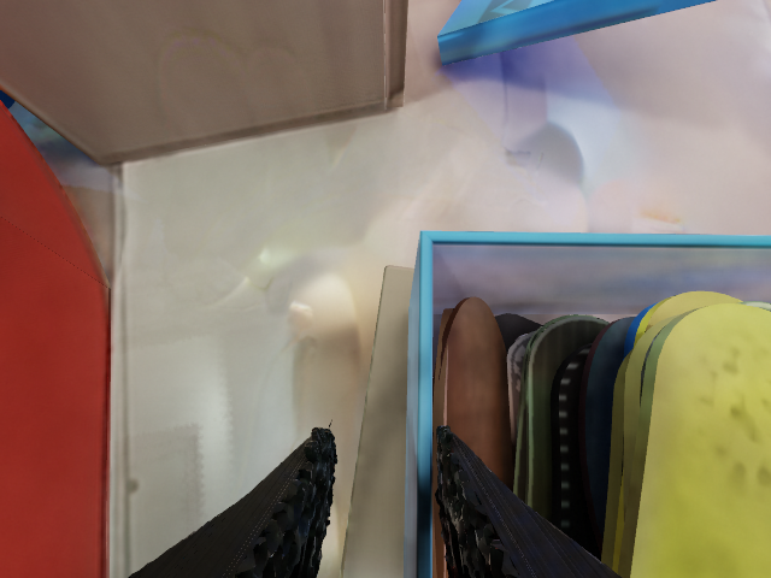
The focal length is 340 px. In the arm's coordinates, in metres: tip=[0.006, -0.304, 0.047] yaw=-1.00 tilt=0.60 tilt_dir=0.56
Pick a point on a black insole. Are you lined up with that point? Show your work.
Black insole: at (561, 397)
Spot straight below the gripper: (387, 415)
Error right in the picture ≈ 0.075 m
Error up in the picture ≈ 0.011 m
Picture right, in the arm's axes = (cos(yaw), sin(yaw)) = (cos(-1.00), sin(-1.00)) = (0.540, -0.841)
Picture up, in the arm's axes = (-sin(yaw), cos(yaw)) = (0.841, 0.540)
Move = error right * picture right + error up * picture up = 0.075 * (0.540, -0.841) + 0.011 * (0.841, 0.540) = (0.050, -0.057) m
New position = tip + move = (0.006, -0.304) + (0.050, -0.057) = (0.056, -0.361) m
Length of the move = sqrt(0.050^2 + (-0.057)^2) = 0.076 m
Lined up (within 0.02 m)? 0.076 >= 0.02, so no
